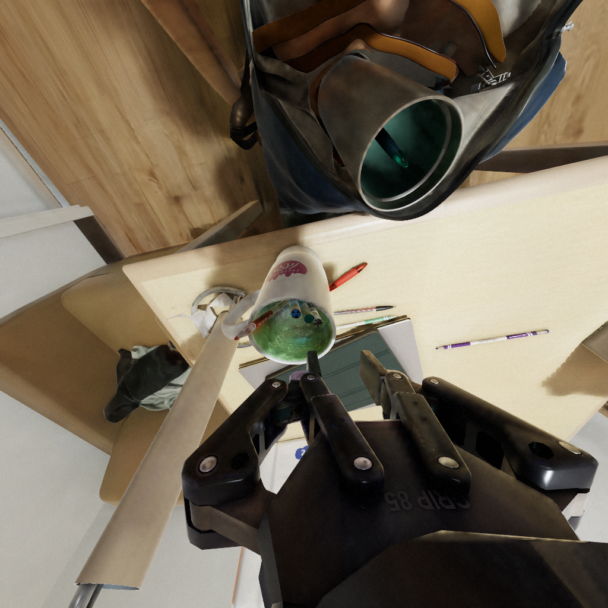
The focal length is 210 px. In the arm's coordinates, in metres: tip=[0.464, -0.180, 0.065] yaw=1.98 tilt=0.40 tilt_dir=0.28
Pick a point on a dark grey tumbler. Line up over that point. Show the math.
Dark grey tumbler: pixel (392, 102)
Going straight down, the gripper lands at: (333, 328)
Gap right in the picture ≈ 0.027 m
Gap up in the picture ≈ 0.161 m
Picture right, in the arm's axes = (cos(yaw), sin(yaw)) = (cos(1.98), sin(1.98)) = (-0.398, 0.917)
Picture up, in the arm's axes = (-sin(yaw), cos(yaw)) = (-0.917, -0.398)
Move = gap right · picture right + gap up · picture up = 0.027 · (-0.398, 0.917) + 0.161 · (-0.917, -0.398) = (-0.158, -0.039) m
Goal = tip + move = (0.464, -0.180) + (-0.158, -0.039) = (0.306, -0.219) m
Distance to move = √((-0.158)² + (-0.039)²) = 0.163 m
Already lined up (within 0.02 m)? 0.163 ≥ 0.02, so no
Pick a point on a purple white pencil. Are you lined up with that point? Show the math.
Purple white pencil: pixel (537, 332)
Going straight down, the gripper lands at: (333, 328)
Gap right in the picture ≈ 0.385 m
Gap up in the picture ≈ -0.115 m
Picture right, in the arm's axes = (cos(yaw), sin(yaw)) = (cos(1.98), sin(1.98)) = (-0.398, 0.917)
Picture up, in the arm's axes = (-sin(yaw), cos(yaw)) = (-0.917, -0.398)
Move = gap right · picture right + gap up · picture up = 0.385 · (-0.398, 0.917) + (-0.115) · (-0.917, -0.398) = (-0.048, 0.399) m
Goal = tip + move = (0.464, -0.180) + (-0.048, 0.399) = (0.416, 0.219) m
Distance to move = √((-0.048)² + 0.399²) = 0.402 m
Lined up (within 0.02 m)? 0.402 ≥ 0.02, so no
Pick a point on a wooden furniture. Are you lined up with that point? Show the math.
Wooden furniture: pixel (199, 47)
Going straight down, the gripper lands at: (333, 328)
Gap right in the picture ≈ -0.165 m
Gap up in the picture ≈ 0.238 m
Picture right, in the arm's axes = (cos(yaw), sin(yaw)) = (cos(1.98), sin(1.98)) = (-0.398, 0.917)
Picture up, in the arm's axes = (-sin(yaw), cos(yaw)) = (-0.917, -0.398)
Move = gap right · picture right + gap up · picture up = -0.165 · (-0.398, 0.917) + 0.238 · (-0.917, -0.398) = (-0.153, -0.246) m
Goal = tip + move = (0.464, -0.180) + (-0.153, -0.246) = (0.311, -0.426) m
Distance to move = √((-0.153)² + (-0.246)²) = 0.290 m
Lined up (within 0.02 m)? 0.290 ≥ 0.02, so no
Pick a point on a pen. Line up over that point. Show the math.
Pen: pixel (398, 158)
Going straight down, the gripper lands at: (333, 328)
Gap right in the picture ≈ 0.060 m
Gap up in the picture ≈ 0.132 m
Picture right, in the arm's axes = (cos(yaw), sin(yaw)) = (cos(1.98), sin(1.98)) = (-0.398, 0.917)
Picture up, in the arm's axes = (-sin(yaw), cos(yaw)) = (-0.917, -0.398)
Move = gap right · picture right + gap up · picture up = 0.060 · (-0.398, 0.917) + 0.132 · (-0.917, -0.398) = (-0.145, 0.002) m
Goal = tip + move = (0.464, -0.180) + (-0.145, 0.002) = (0.319, -0.178) m
Distance to move = √((-0.145)² + 0.002²) = 0.145 m
Already lined up (within 0.02 m)? 0.145 ≥ 0.02, so no
